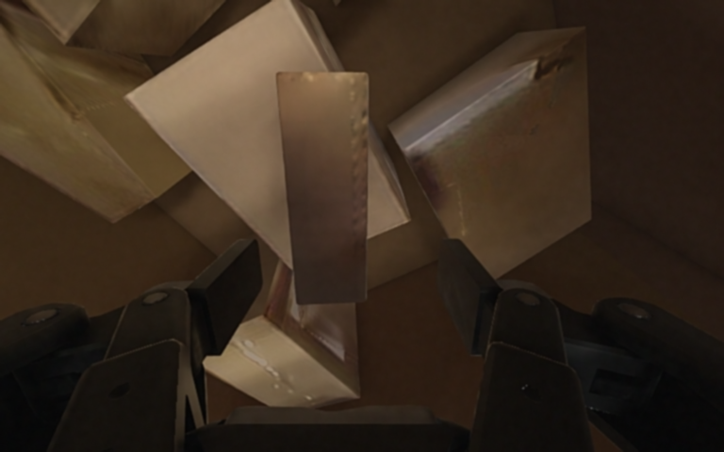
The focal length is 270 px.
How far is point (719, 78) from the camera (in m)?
0.200
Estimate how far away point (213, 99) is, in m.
0.204
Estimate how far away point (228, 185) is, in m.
0.242
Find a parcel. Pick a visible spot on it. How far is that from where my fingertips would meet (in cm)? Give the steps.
Where the fingertips would meet: at (350, 256), depth ≈ 11.3 cm
Parcel: at (337, 237), depth ≈ 15.8 cm
Forward = object depth − fingertip depth = 15.8 − 11.3 = 4.5 cm
Right of the fingertips ≈ -1.0 cm
Down from the fingertips ≈ -0.6 cm
Distance = √(forward² + right² + down²) = √(4.5² + (-1.0)² + (-0.6)²) = 4.6 cm
